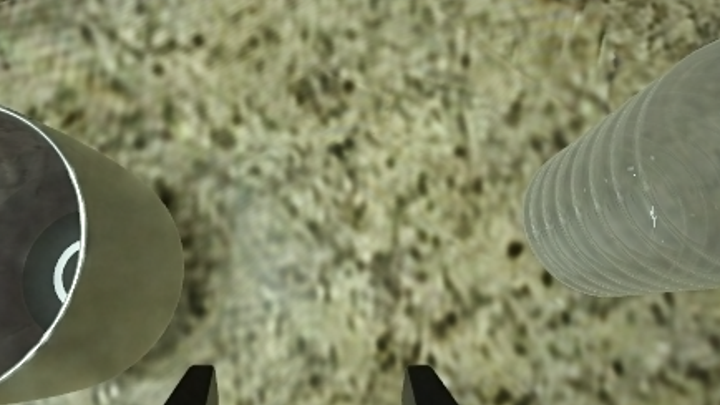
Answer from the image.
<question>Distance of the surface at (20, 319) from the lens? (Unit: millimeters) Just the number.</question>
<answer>226</answer>
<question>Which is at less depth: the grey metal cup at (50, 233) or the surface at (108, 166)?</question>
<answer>surface at (108, 166)</answer>
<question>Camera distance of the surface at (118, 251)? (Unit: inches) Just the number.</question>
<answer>6.2</answer>
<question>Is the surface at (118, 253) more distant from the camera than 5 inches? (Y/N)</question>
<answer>Y</answer>
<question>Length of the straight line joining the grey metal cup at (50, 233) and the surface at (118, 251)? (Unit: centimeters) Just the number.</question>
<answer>10.0</answer>
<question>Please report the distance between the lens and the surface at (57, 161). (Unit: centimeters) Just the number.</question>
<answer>20.9</answer>
